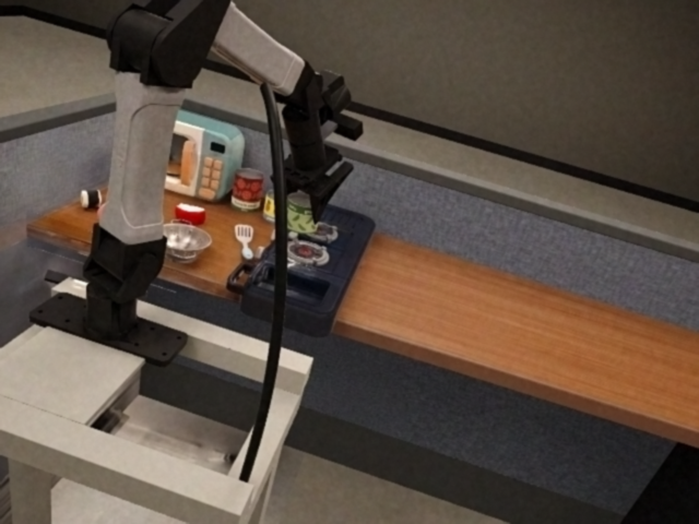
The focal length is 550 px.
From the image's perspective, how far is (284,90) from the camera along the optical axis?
77.1 cm

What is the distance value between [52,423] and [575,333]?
0.886 metres

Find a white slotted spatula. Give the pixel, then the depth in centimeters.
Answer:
(243, 240), 106.5 centimeters

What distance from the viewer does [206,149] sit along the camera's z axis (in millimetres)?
1131

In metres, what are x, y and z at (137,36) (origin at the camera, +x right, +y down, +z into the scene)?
(-0.225, -0.238, 0.584)

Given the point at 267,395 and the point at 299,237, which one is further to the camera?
the point at 299,237

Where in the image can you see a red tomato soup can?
(250, 192)

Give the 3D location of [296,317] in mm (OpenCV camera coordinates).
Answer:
(-81, 84, 840)

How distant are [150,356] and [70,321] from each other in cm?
12.4

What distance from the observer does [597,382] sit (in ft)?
3.046

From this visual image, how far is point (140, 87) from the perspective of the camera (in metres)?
0.600

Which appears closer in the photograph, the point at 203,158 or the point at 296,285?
the point at 296,285

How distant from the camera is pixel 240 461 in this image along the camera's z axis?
26.05 inches

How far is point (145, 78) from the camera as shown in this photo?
58.7 centimetres

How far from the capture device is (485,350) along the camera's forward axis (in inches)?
36.68

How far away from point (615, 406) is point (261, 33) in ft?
2.519

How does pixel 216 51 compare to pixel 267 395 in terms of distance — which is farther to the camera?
pixel 216 51

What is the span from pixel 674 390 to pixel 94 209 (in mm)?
1100

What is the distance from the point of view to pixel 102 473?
571 mm
